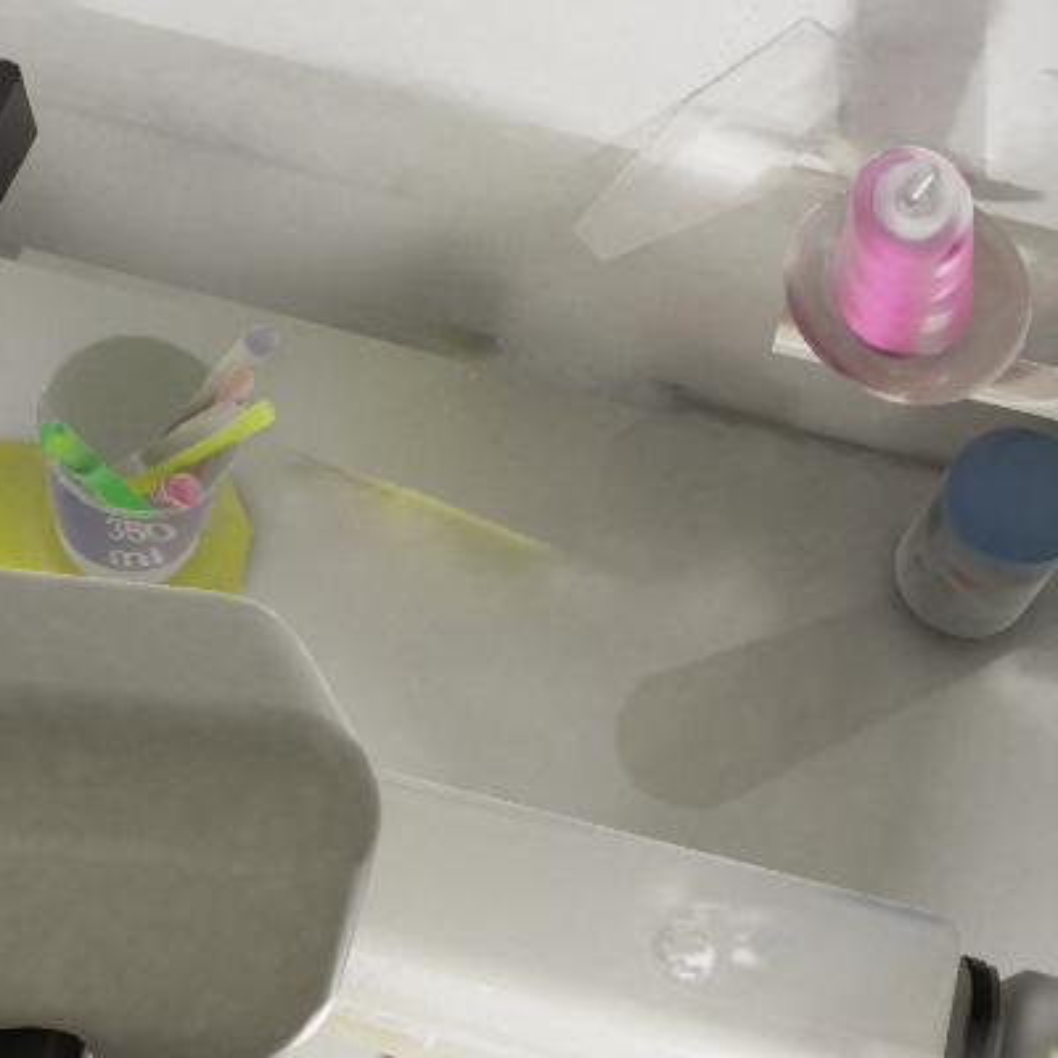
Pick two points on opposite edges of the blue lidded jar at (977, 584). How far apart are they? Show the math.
Real span ≈ 6.0 cm
Edge pixels: (905, 536), (1020, 613)
Span in pixels = √((1020 − 905)² + (613 − 536)²) = 138 px
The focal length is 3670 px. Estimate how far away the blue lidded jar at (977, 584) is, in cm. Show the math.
Depth = focal length × real span ÷ span in pixels = 3670 × 6.0 ÷ 138 = 159.6 cm
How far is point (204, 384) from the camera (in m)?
1.516
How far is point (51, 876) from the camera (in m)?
0.777
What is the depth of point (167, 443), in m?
1.527
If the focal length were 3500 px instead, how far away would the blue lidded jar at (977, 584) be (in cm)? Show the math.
Depth = focal length × real span ÷ span in pixels = 3500 × 6.0 ÷ 138 = 152.2 cm
